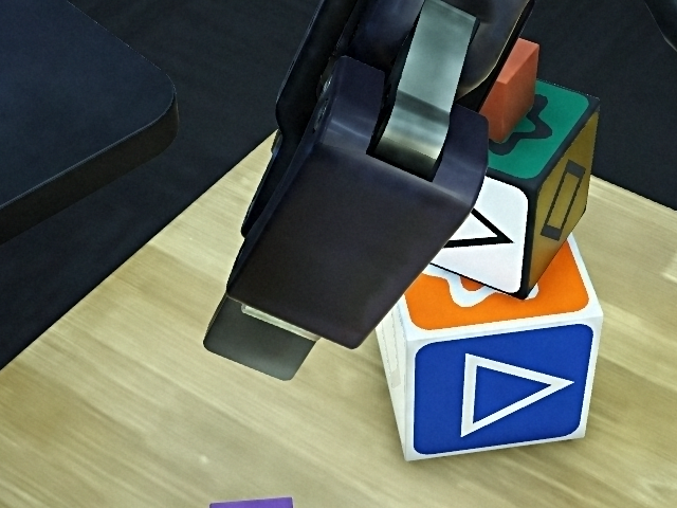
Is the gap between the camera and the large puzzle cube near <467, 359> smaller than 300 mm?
No.
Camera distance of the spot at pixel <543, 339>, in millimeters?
496
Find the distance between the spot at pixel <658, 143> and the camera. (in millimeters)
1788
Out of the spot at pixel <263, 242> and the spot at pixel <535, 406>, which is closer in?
spot at pixel <263, 242>
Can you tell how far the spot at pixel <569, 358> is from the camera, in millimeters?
505
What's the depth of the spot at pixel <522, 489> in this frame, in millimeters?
525
